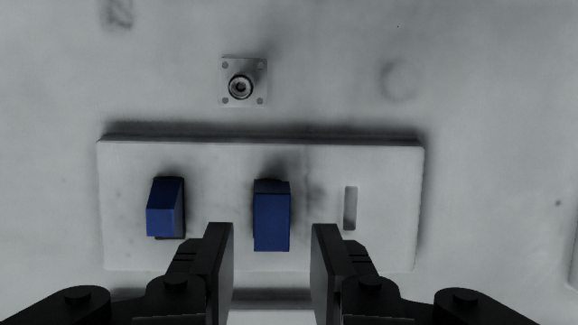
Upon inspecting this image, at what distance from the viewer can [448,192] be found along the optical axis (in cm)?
20.5

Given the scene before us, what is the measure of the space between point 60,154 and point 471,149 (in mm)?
152

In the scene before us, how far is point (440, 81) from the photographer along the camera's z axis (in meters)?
0.195

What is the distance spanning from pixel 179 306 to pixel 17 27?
132mm

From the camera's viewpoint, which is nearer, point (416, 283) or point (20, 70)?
point (20, 70)

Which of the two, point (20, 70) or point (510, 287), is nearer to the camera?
point (20, 70)

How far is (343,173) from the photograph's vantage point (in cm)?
19.3

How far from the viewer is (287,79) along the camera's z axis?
19.3cm

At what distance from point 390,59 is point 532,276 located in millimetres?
105

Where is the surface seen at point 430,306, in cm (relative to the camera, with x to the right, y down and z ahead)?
(3.0, 3.1, 11.5)

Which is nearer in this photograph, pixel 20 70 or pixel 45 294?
pixel 20 70

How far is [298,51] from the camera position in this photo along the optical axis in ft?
0.625

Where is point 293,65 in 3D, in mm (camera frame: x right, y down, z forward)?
(2, -35, 192)

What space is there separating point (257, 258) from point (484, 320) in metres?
0.110

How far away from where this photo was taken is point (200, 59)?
19.0cm

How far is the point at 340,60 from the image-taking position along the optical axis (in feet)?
0.629

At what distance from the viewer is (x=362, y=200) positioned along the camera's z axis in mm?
196
